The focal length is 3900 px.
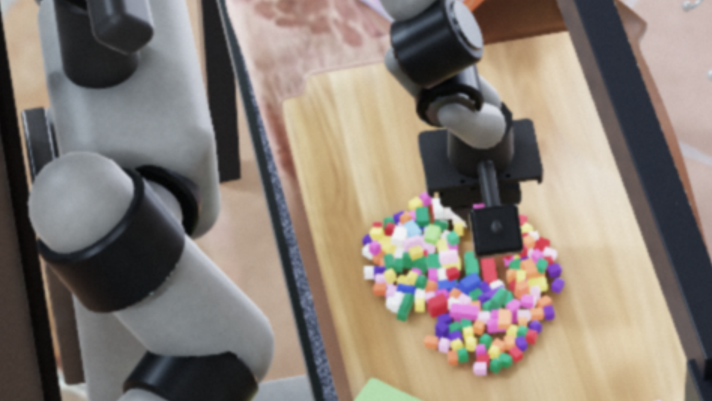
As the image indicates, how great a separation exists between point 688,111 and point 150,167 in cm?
133.6

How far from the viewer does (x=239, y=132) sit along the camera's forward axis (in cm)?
417.3

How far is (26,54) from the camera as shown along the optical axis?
13.942 feet

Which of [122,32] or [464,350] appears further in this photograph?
[464,350]

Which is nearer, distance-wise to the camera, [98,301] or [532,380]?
[98,301]

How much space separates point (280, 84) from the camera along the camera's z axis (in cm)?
364.7

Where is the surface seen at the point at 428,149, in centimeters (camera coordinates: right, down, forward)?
(6.3, -4.5, 340.2)

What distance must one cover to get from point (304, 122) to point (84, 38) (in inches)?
27.18

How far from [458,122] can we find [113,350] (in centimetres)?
37.2

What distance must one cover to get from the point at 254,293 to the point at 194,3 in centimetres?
40.4

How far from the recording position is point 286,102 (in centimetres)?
360.5

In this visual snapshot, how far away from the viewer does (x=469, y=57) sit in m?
3.245

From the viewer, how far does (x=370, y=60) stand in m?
3.661

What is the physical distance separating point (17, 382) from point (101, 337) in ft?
0.388

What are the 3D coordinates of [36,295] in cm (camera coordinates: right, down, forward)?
(-25.6, 7.6, 313.0)

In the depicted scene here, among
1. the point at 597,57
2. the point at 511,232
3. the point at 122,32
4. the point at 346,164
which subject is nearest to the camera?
the point at 597,57

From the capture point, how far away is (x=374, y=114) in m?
3.593

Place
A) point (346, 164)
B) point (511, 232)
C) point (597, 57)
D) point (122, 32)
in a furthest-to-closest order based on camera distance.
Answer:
point (346, 164)
point (511, 232)
point (122, 32)
point (597, 57)

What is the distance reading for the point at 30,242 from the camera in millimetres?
3076

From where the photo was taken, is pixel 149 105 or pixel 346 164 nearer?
pixel 149 105

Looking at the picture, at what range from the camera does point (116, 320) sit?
122.22 inches

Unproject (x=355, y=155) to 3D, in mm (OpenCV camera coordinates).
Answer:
(-1, -41, 3564)

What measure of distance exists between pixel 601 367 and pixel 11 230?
61.8 centimetres
